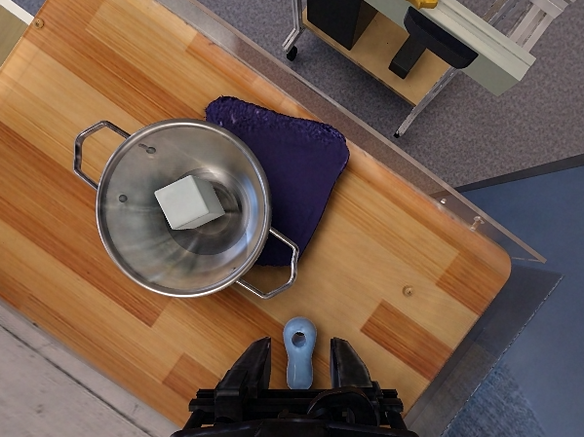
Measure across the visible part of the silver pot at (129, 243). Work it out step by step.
Real size ≈ 9.8 cm
Edges: (184, 297), (188, 117)
Size in pixels = √((188 - 184)² + (297 - 117)²) = 180 px
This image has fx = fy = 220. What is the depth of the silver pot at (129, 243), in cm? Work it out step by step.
Depth = focal length · real size / size in pixels = 220 · 9.8 / 180 = 12.0 cm
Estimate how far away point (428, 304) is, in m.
0.16
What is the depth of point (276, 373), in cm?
16.6
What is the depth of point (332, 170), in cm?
15.2
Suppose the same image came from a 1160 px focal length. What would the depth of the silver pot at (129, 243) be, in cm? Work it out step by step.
Depth = focal length · real size / size in pixels = 1160 · 9.8 / 180 = 63.2 cm
